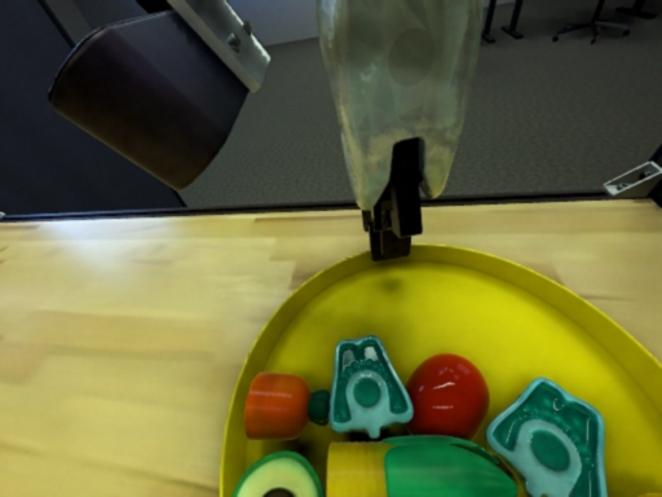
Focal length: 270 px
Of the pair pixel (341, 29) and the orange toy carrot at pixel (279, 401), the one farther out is the orange toy carrot at pixel (279, 401).
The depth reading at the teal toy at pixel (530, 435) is 134mm.
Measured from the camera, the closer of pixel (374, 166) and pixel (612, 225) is pixel (374, 166).
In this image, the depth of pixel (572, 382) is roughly 163mm.
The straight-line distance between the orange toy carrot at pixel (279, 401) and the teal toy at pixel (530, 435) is 131mm.
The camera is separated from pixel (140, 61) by 70mm.
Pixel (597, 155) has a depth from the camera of 1494mm.
